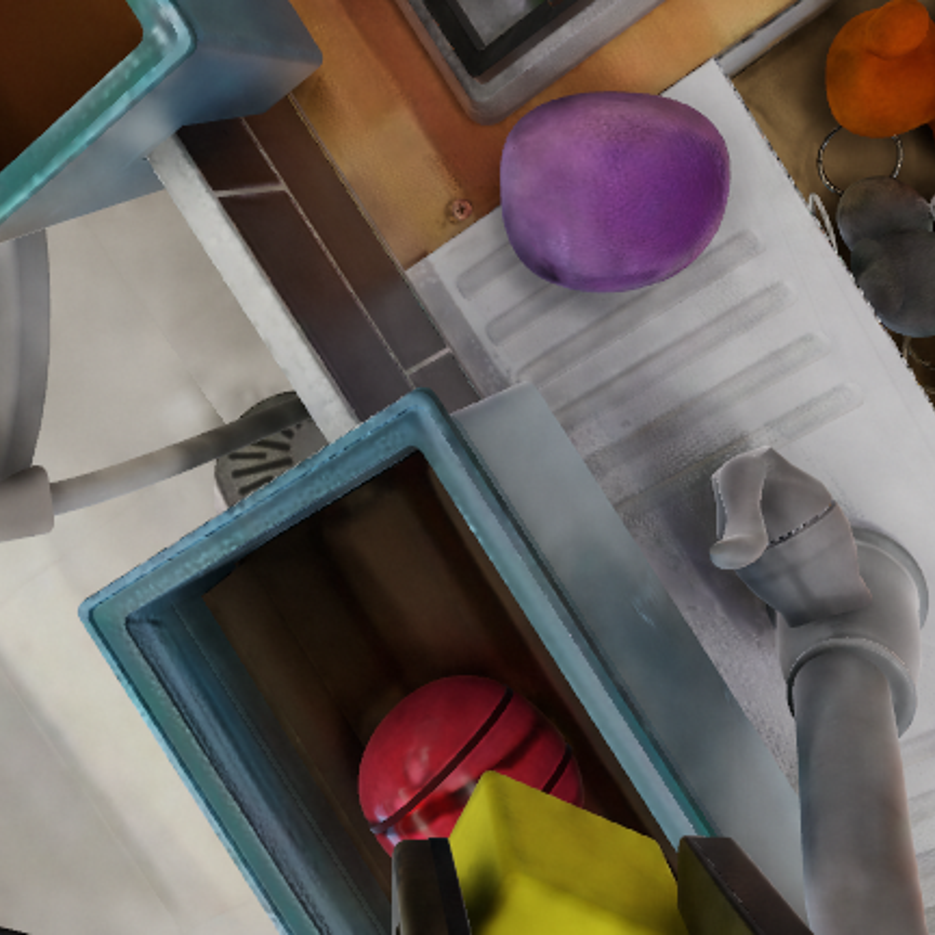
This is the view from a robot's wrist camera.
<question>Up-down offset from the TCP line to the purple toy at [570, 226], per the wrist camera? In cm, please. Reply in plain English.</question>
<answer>Viewed through the wrist-mounted camera, the purple toy at [570, 226] is displaced vertically from the gripper's boresight by 10.7 cm up.</answer>
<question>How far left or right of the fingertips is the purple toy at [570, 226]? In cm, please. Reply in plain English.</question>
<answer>The off-center distance of the purple toy at [570, 226] from the gripper centerline is 3.2 cm to the right.</answer>
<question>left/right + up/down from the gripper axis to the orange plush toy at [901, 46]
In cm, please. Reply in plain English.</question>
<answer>To line the gripper up with the orange plush toy at [901, 46] in its own frame, it should move 14.2 cm to the right and 16.7 cm up.</answer>
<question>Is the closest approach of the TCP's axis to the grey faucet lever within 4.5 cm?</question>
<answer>Nope.</answer>
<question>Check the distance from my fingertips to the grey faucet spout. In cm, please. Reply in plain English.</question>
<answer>The gap from the gripper tips to the grey faucet spout is around 8.8 cm.</answer>
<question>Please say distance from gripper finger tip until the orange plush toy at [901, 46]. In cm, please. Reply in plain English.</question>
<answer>The orange plush toy at [901, 46] sits 31.2 cm from the gripper's fingertips.</answer>
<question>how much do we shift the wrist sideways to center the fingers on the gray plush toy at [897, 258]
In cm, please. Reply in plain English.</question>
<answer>Lining my fingers up with the gray plush toy at [897, 258] takes a sideways move of 15.1 cm to the right.</answer>
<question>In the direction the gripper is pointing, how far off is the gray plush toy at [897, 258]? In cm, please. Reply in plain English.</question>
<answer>Moving straight along its axis, the tool tip reaches the level of the gray plush toy at [897, 258] after 23.9 cm.</answer>
